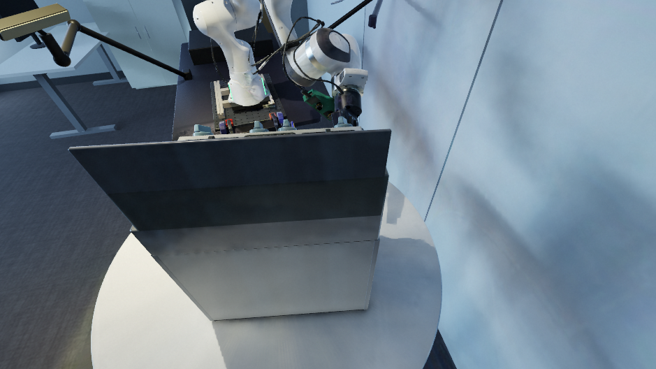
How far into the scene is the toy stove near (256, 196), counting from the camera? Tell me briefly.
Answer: I'd say 37.1 centimetres.
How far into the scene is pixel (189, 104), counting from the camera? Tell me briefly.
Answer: I'd say 134.7 centimetres.
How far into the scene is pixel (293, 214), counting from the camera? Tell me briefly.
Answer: I'd say 40.1 centimetres.
